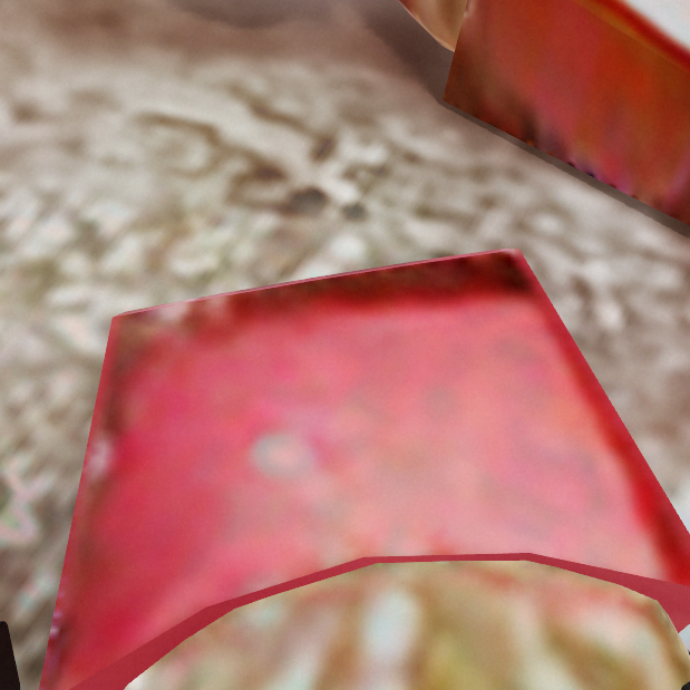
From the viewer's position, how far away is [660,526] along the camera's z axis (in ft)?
0.352

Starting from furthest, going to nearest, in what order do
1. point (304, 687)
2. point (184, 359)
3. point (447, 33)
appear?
point (447, 33) > point (184, 359) > point (304, 687)

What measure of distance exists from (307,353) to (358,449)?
0.051 feet

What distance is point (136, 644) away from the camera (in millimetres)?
103

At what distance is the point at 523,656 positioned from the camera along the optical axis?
0.336ft

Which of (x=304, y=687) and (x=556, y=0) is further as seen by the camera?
(x=556, y=0)

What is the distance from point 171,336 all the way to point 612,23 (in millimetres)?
77

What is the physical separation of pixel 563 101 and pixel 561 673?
0.301 feet

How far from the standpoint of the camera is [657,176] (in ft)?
0.511

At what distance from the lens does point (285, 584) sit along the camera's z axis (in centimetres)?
10.6

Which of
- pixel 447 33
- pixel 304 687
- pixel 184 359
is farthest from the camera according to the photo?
pixel 447 33

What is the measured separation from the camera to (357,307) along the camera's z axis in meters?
0.126

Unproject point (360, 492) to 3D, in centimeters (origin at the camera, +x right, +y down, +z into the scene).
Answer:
(0.2, 1.7, 11.0)

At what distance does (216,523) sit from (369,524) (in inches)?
0.69

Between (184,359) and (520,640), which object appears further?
(184,359)

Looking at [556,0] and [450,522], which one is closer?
[450,522]

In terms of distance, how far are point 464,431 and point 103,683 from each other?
49 mm

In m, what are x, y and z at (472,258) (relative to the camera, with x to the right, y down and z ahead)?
(0.017, -0.012, 0.130)

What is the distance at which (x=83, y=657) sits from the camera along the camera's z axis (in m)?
0.103

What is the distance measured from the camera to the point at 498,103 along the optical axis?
0.164 meters

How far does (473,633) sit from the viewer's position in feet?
0.340

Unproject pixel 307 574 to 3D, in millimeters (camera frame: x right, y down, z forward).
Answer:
(-4, 25, 105)
